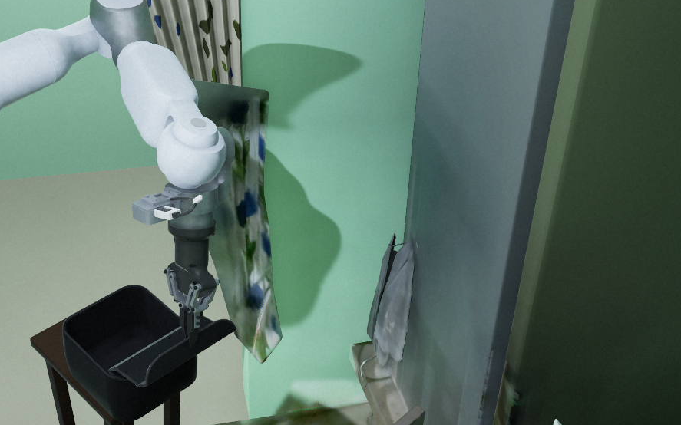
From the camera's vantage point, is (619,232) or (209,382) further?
(209,382)

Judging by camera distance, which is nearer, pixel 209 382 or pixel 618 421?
pixel 618 421

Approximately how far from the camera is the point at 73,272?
9.081 feet

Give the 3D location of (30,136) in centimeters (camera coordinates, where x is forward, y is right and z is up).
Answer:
(303.6, -104.5, 25.5)

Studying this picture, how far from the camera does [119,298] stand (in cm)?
161.1

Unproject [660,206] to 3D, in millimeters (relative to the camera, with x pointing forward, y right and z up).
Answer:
(1357, 482, 9)

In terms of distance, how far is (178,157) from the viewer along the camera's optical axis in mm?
1230

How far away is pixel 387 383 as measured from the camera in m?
2.165

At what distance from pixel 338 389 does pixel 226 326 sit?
1020 millimetres

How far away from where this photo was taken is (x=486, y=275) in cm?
151.0

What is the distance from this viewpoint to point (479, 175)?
1.479 metres

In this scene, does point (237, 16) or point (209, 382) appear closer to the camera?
point (237, 16)

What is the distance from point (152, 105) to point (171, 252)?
1613 millimetres

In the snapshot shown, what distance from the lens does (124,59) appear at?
4.546 ft

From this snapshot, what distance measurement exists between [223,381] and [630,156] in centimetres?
148.9

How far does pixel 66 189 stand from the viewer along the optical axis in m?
3.089

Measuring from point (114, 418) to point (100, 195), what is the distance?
1.674 metres
